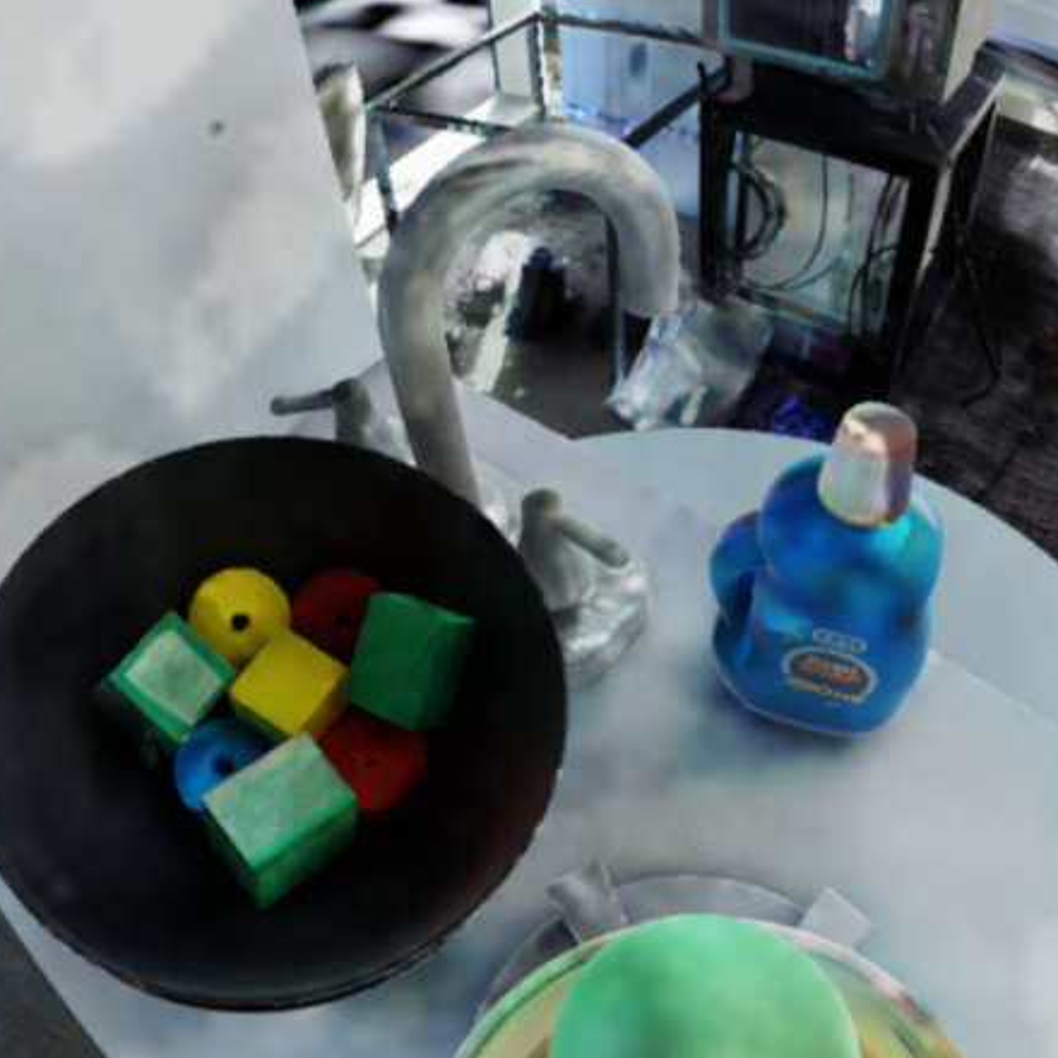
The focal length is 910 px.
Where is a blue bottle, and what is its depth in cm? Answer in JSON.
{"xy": [782, 583], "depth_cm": 24.9}
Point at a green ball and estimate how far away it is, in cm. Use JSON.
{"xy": [693, 1030], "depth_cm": 14.5}
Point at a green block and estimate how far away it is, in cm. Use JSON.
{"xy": [145, 688], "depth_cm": 24.2}
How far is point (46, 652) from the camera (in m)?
0.235
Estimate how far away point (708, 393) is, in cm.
194.8
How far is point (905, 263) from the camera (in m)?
1.529
